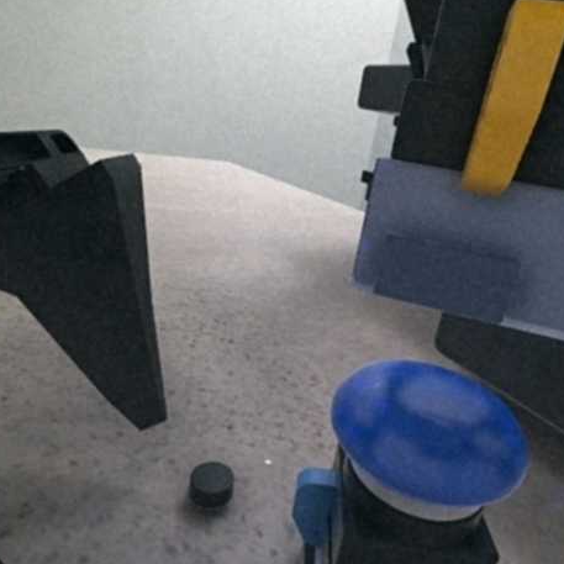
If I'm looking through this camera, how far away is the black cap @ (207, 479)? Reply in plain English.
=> It's 138 mm away.
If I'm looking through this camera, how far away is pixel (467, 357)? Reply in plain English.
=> It's 203 mm away.
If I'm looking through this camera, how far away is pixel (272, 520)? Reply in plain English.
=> It's 137 mm away.
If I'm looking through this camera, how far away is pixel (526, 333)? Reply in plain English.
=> It's 178 mm away.
